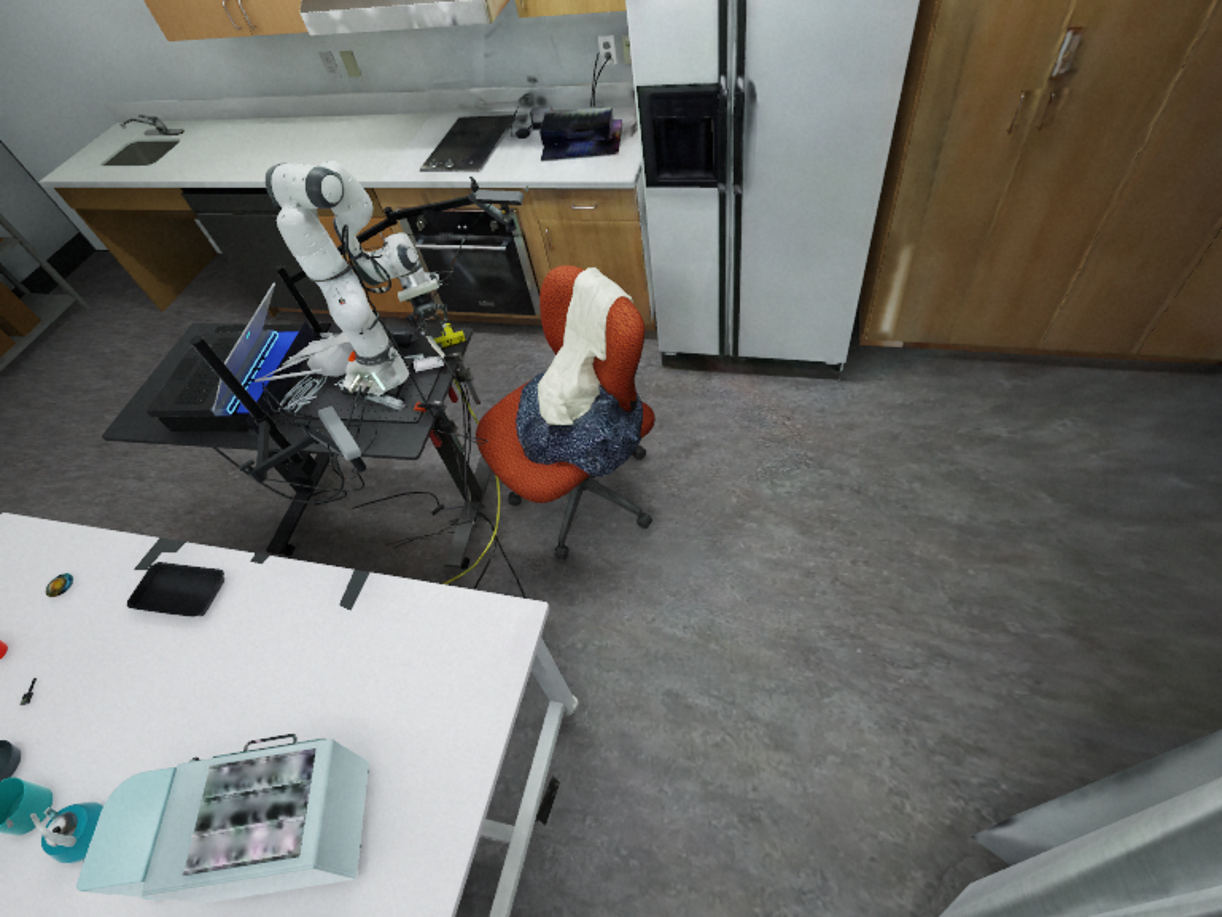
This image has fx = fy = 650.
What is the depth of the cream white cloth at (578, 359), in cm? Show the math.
Physical size ≈ 50.1 cm
Endpoints: (555, 424), (608, 278)
Apparent size = √((608 - 555)² + (424 - 278)²) = 155 px
Distance from the camera = focal length × physical size / apparent size = 650 × 50.1 / 155 = 210.1 cm
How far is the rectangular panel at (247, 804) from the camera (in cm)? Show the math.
Physical size ≈ 19.6 cm
Endpoints: (240, 761), (257, 864)
Apparent size = √((257 - 240)² + (864 - 761)²) = 104 px
Distance from the camera = focal length × physical size / apparent size = 650 × 19.6 / 104 = 122.5 cm
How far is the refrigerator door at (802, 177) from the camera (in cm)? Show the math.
Physical size ≈ 50.8 cm
Endpoints: (731, 175), (883, 181)
Apparent size = √((883 - 731)² + (181 - 175)²) = 152 px
Distance from the camera = focal length × physical size / apparent size = 650 × 50.8 / 152 = 217.2 cm
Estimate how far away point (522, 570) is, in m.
2.601
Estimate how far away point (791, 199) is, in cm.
234.6
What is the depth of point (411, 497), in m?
2.904
